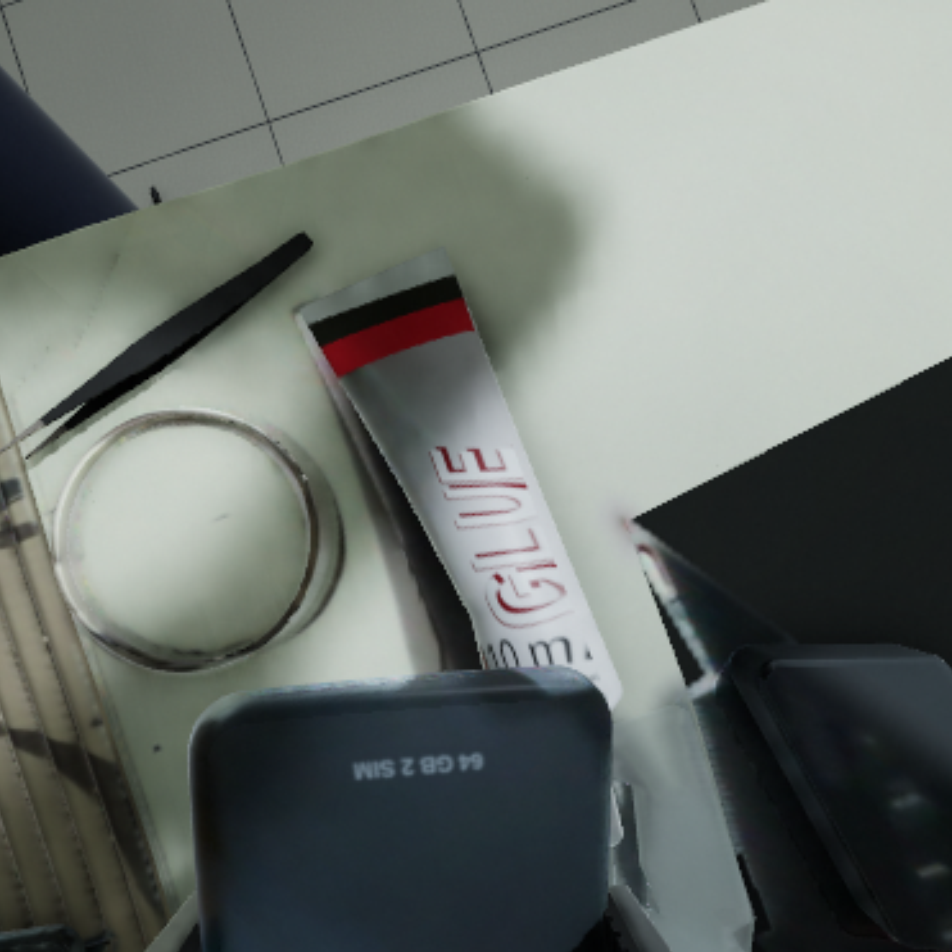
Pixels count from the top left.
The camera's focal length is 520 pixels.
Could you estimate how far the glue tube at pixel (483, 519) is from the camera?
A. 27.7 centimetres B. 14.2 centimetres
B. 14.2 centimetres

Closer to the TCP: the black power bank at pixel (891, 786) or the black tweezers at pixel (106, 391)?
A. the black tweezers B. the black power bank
B. the black power bank

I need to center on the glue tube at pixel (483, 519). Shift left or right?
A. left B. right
B. right

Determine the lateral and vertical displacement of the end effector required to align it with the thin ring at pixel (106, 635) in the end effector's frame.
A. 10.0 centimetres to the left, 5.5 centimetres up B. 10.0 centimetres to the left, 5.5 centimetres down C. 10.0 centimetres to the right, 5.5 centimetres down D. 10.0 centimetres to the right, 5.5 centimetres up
A. 10.0 centimetres to the left, 5.5 centimetres up

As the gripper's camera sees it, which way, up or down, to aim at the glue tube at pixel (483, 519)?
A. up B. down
A. up

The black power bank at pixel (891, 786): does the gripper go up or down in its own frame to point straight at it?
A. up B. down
A. up

